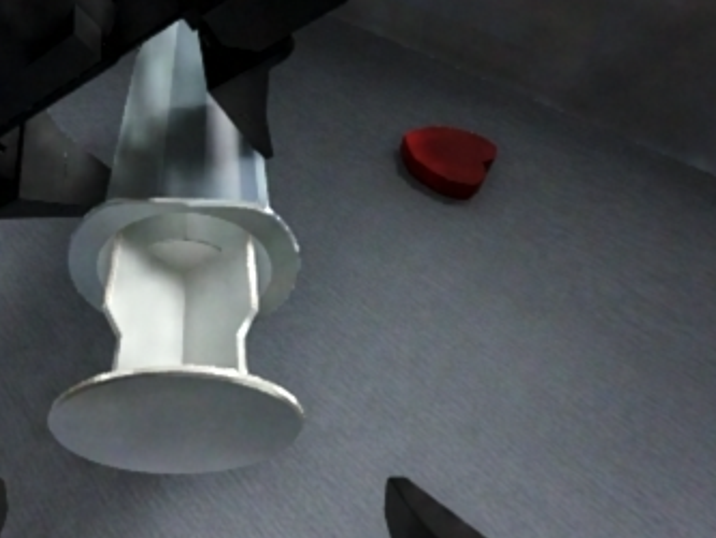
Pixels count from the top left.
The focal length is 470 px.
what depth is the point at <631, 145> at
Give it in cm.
41.3 centimetres
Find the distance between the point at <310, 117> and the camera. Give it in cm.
37.2 centimetres
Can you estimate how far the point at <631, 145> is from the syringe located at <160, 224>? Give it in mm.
369 millimetres
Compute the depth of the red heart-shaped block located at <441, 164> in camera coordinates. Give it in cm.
33.6 centimetres
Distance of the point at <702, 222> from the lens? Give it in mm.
365 millimetres
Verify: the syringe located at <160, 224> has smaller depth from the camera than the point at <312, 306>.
Yes
